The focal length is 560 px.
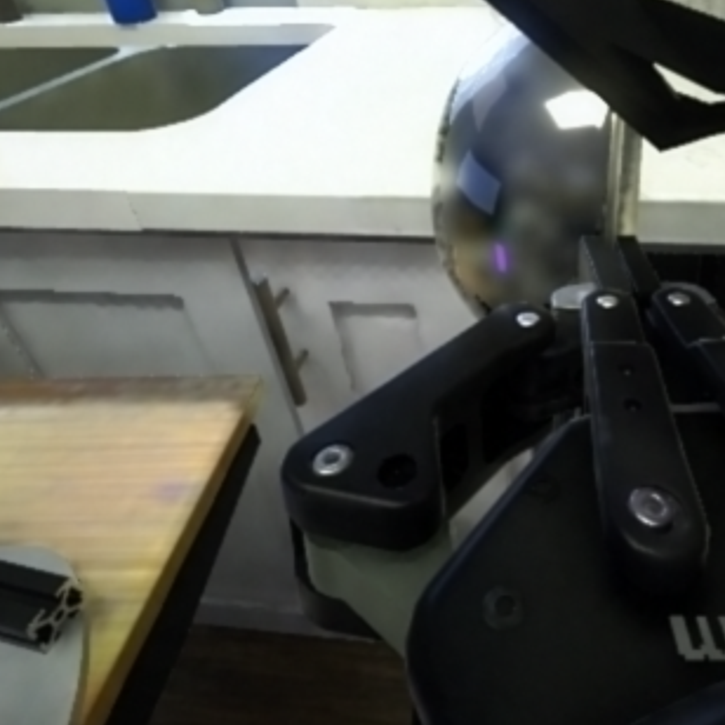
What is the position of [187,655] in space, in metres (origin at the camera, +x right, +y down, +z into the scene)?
(-0.227, 0.412, 1.275)

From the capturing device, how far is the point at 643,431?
0.079 m

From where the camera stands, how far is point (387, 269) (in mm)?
500

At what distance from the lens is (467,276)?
205 mm

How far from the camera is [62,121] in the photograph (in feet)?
2.984

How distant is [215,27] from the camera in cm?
93.1

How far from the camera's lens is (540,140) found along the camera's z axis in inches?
6.10

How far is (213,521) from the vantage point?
49.2cm

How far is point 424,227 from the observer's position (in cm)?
42.9

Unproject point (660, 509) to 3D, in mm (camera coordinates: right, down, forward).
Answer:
(37, 16, 70)

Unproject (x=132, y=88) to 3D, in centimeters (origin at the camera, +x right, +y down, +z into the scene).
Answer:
(-36.5, -48.4, 99.6)

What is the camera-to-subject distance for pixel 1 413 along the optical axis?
0.575 meters
